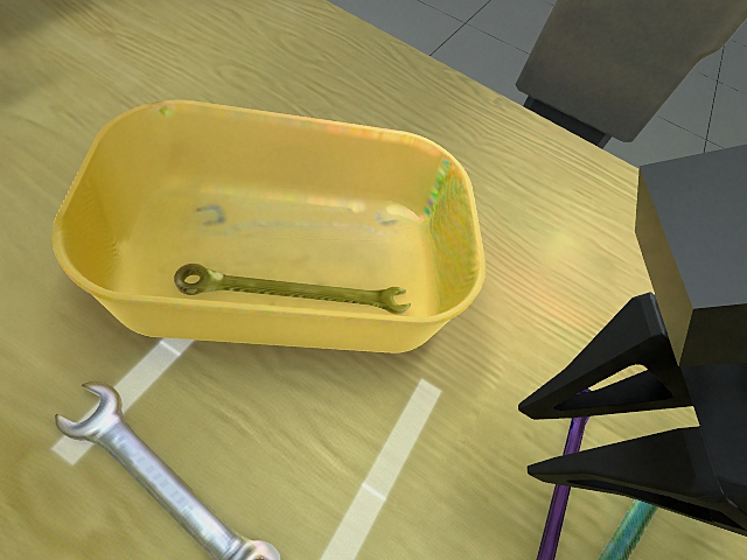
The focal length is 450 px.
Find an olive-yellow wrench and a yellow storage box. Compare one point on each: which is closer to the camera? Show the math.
Olive-yellow wrench: pixel (376, 300), depth ≈ 32.8 cm
Yellow storage box: pixel (251, 187), depth ≈ 36.7 cm
Compare the depths: 32.8 < 36.7
Closer to the camera: olive-yellow wrench
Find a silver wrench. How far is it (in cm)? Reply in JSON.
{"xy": [155, 478], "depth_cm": 24.3}
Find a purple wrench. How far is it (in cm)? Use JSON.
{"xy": [550, 537], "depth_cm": 26.5}
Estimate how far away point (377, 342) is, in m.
0.28
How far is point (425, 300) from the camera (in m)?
0.34
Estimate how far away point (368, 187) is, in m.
0.37
